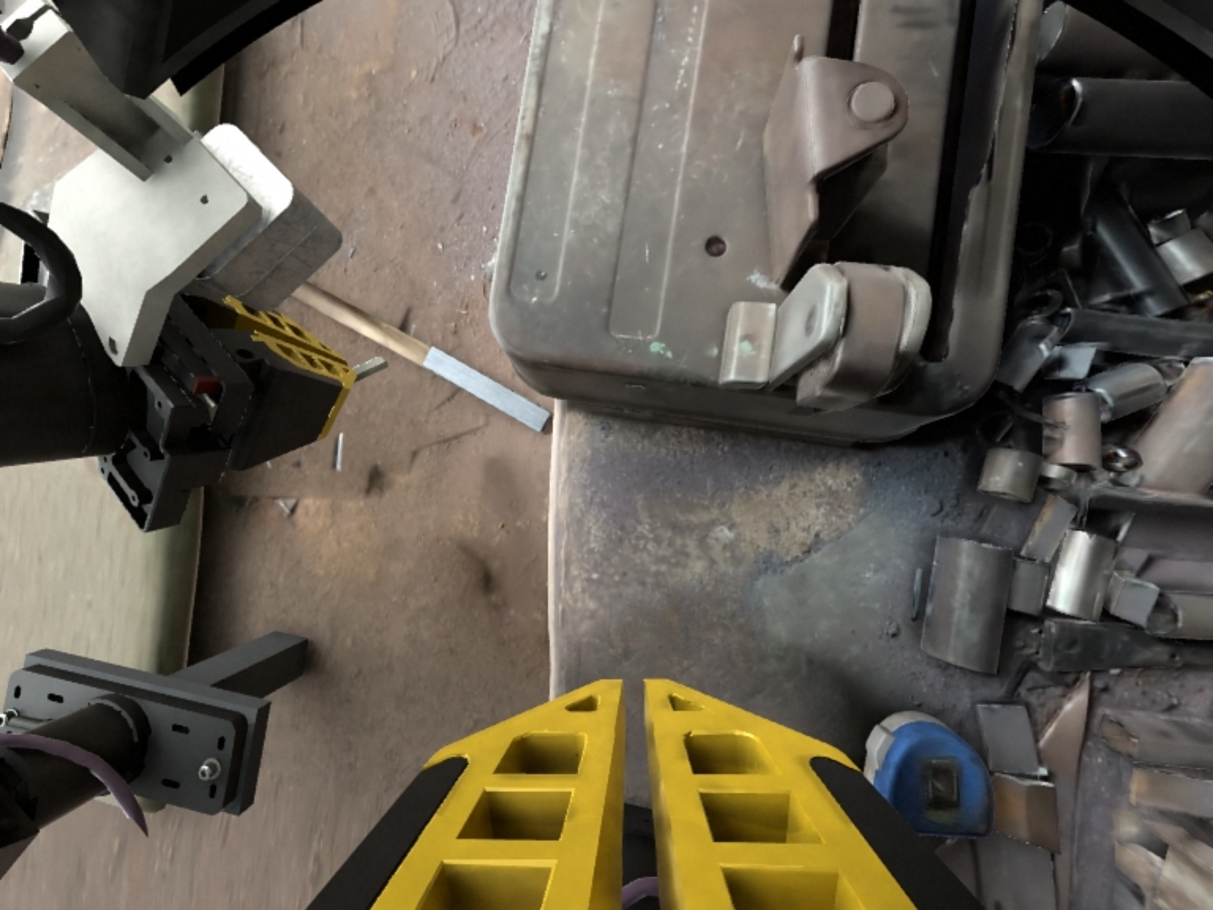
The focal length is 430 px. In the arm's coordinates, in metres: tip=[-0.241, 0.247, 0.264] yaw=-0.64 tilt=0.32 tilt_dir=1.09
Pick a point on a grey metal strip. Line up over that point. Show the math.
Grey metal strip: pixel (461, 378)
Spot straight below the gripper: (646, 541)
Offset right in the image: about -0.195 m
Offset up in the image: about 0.156 m
Image right, in the arm's axes = (cos(yaw), sin(yaw)) = (cos(-0.64), sin(-0.64)) = (0.802, -0.597)
Image up, in the arm's axes = (-sin(yaw), cos(yaw)) = (0.597, 0.802)
Move = offset right * image right + offset up * image up = -0.195 * (0.802, -0.597) + 0.156 * (0.597, 0.802) = (-0.063, 0.242) m
Target = tip + move = (-0.241, 0.247) + (-0.063, 0.242) = (-0.304, 0.489) m
Length of the move = sqrt((-0.063)^2 + 0.242^2) = 0.250 m
Lined up before the move (within 0.02 m)? 0.250 >= 0.02, so no
